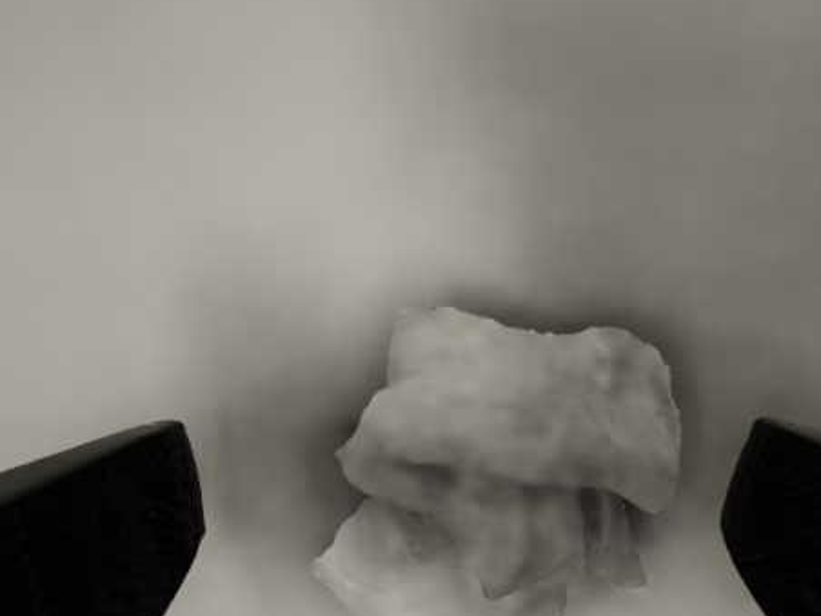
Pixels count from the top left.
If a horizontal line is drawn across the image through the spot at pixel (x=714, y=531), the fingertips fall above it.
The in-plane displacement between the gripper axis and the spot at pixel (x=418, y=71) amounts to 0.7 cm to the left and 5.9 cm up.
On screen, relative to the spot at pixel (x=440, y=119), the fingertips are lower.
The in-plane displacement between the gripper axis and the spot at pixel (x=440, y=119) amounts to 0.4 cm to the left and 5.3 cm up.
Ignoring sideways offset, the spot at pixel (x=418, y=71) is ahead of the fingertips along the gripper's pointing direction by 1.2 cm.
